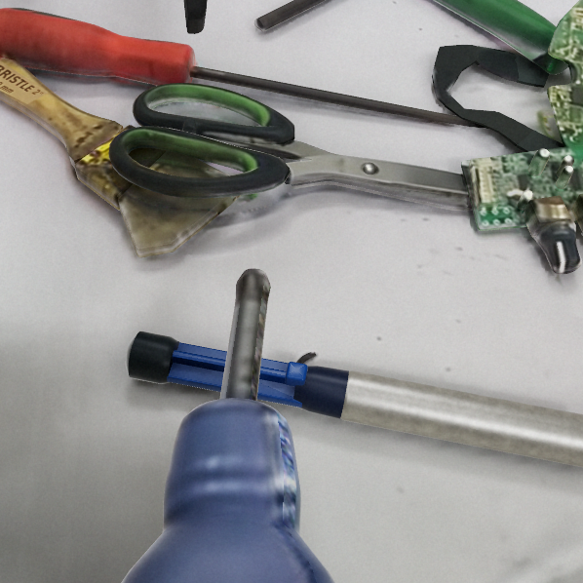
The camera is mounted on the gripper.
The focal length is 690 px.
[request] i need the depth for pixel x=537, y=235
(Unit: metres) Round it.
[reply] Pixel x=537, y=235 sits about 0.29 metres away.
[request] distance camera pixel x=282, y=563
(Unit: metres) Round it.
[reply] Approximately 0.09 metres.
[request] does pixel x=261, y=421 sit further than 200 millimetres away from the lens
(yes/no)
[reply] No
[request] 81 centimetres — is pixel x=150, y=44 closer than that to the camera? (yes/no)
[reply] Yes
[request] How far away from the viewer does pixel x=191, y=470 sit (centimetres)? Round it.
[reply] 11 centimetres or so.
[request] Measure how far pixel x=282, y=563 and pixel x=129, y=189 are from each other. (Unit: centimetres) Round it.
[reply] ~22 centimetres
